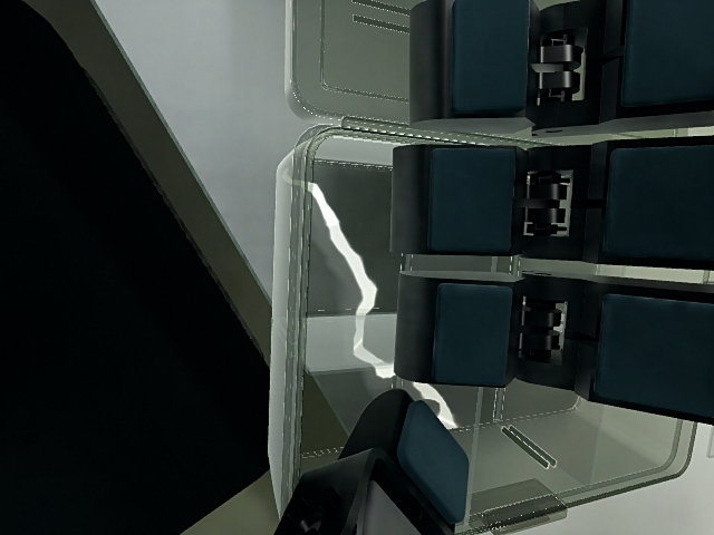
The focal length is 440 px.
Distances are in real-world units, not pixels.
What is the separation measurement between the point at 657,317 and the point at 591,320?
0.012m

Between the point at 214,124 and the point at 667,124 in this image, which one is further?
the point at 214,124

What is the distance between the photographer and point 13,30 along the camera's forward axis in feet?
1.235

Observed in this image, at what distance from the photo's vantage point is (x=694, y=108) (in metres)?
0.085

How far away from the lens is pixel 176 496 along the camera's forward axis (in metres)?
0.496

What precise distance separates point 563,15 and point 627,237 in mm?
51

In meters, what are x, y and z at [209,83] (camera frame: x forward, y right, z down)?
(0.133, -0.045, -0.056)

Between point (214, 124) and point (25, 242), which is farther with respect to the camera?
point (25, 242)

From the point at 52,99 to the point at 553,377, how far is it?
1.523 feet

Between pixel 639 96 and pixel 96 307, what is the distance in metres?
0.472

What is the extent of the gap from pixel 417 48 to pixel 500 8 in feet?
0.058

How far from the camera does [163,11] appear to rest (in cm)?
12.6

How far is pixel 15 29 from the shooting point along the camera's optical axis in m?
0.377

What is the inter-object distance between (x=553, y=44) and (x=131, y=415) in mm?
503

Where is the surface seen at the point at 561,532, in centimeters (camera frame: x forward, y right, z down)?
(22.9, 10.6, 13.7)

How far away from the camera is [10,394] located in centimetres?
42.0

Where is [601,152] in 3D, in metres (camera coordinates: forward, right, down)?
(0.095, 0.052, -0.025)

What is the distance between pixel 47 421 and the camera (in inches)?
17.13

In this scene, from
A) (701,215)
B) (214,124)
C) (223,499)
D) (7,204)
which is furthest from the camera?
(223,499)

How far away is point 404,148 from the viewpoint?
0.324 feet

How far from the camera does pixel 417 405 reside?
0.101m

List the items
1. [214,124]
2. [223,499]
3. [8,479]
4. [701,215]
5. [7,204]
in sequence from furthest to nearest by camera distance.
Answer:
[223,499]
[8,479]
[7,204]
[214,124]
[701,215]

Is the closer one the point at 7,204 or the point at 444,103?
the point at 444,103
